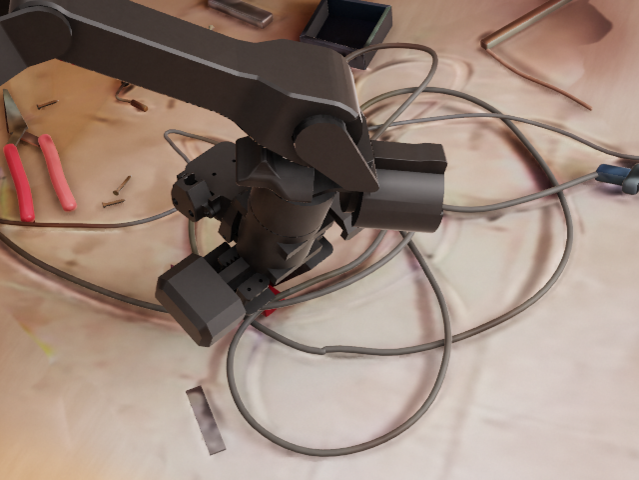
camera range to point x=28, y=98 = 1.204 meters
measured distance point x=92, y=5 to the grey metallic bar located at x=250, y=12 = 0.566 meters
the grey metallic bar located at x=250, y=12 depth estimate = 1.259 meters
